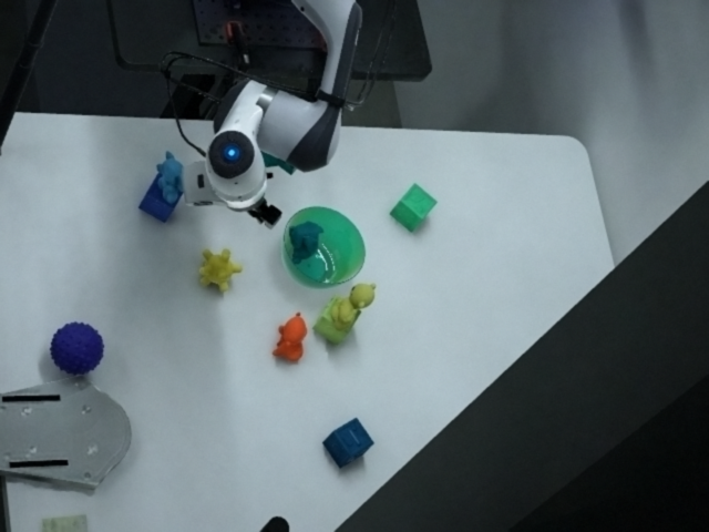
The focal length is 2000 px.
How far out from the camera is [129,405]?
3.281 metres

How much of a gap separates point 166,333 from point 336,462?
1.182 feet

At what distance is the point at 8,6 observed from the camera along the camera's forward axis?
4.438 m

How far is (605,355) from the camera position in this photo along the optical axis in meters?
1.376

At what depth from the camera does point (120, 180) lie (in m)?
3.467

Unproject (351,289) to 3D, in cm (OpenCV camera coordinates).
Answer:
(-0.5, 4.1, 341.8)

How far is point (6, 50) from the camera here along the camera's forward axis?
4384 mm

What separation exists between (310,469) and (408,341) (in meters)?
0.325

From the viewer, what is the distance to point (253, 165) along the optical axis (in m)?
2.944

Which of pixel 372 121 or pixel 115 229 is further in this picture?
pixel 372 121

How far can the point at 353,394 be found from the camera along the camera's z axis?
3448 mm

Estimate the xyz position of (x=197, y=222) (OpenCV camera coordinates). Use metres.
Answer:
(-0.274, -0.076, 3.487)

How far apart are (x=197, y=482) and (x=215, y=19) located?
2.770 feet

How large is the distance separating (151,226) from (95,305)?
7.49 inches

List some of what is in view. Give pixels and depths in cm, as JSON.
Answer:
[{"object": "green bowl", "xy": [339, 252], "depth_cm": 353.9}, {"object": "red toy", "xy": [294, 328], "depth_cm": 337.2}, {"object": "green cube", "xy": [415, 206], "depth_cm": 360.8}, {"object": "dark blue cube", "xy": [349, 444], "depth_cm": 333.6}, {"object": "yellow toy", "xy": [346, 305], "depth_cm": 341.5}, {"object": "purple ball", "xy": [85, 346], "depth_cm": 320.5}]

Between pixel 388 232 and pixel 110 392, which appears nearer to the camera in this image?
pixel 110 392

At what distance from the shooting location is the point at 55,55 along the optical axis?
418.8 cm

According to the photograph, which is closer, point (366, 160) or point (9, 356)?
point (9, 356)
